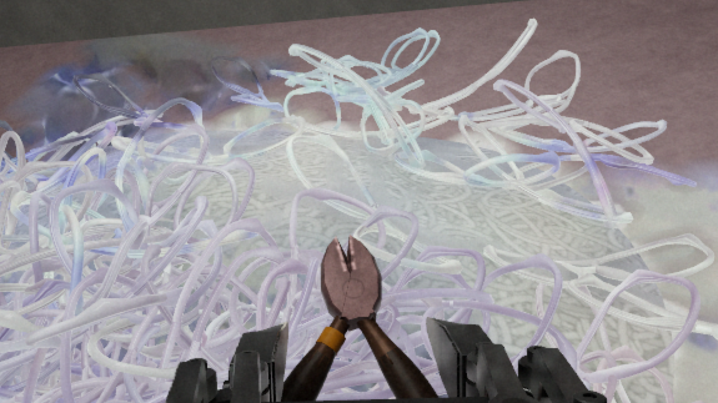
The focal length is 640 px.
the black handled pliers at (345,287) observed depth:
24.0 cm
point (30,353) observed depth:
26.2 cm
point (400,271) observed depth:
36.4 cm
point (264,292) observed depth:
27.8 cm
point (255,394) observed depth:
12.8 cm
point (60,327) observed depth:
22.9 cm
